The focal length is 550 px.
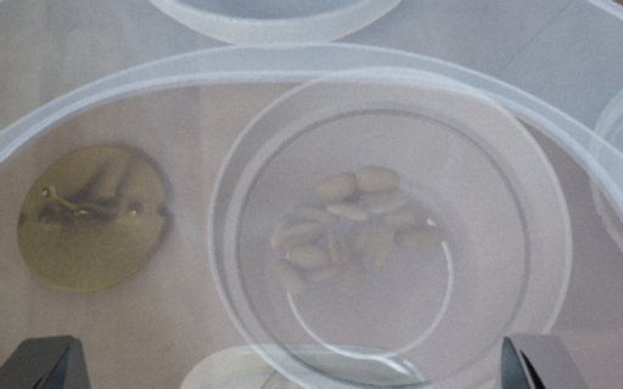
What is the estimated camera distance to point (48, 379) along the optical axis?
0.06 m

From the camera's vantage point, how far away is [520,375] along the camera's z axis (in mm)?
67

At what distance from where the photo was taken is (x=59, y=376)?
6.7cm

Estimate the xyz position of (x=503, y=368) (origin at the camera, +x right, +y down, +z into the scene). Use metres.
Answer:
(0.026, 0.023, 0.074)

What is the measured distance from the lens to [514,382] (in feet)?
0.23

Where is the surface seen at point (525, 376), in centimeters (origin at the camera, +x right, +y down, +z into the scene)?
(2.5, 2.2, 6.6)

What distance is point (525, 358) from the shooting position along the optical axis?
6.8 centimetres

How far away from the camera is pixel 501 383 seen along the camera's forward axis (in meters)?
0.07

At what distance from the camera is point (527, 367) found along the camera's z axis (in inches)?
2.62

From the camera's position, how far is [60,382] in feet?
0.22

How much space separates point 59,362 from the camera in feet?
0.22

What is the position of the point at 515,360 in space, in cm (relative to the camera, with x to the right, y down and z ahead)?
(2.6, 2.1, 6.9)
